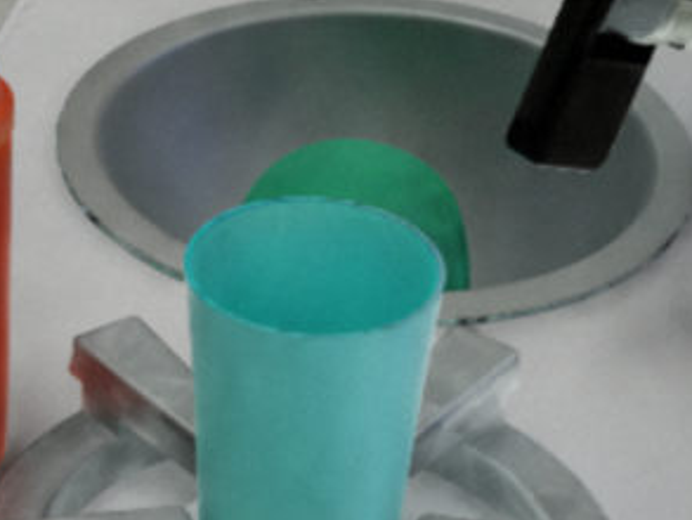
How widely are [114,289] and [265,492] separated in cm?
14.1

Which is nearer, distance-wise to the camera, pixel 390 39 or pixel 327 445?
pixel 327 445

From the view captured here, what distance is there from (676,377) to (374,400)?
142mm

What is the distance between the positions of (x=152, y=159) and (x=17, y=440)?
0.539ft

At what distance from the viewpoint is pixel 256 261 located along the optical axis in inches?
20.97

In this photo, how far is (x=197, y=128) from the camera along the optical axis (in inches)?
29.74

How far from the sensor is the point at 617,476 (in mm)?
594

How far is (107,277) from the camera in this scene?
2.128ft

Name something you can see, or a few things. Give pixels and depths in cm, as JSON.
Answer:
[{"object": "teal cup", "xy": [282, 299], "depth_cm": 53.9}]

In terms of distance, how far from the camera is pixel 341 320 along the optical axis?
541 mm

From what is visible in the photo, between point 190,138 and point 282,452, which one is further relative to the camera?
point 190,138

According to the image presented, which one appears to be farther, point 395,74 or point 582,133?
point 395,74

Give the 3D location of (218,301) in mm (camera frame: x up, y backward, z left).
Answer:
(-8, -529, 25)

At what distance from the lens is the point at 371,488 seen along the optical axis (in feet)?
1.70

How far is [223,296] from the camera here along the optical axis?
0.53 m

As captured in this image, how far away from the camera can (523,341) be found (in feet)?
2.09

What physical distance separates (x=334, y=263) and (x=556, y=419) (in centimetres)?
9.6

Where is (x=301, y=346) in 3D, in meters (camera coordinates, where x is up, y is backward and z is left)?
(-0.016, -0.492, 0.008)
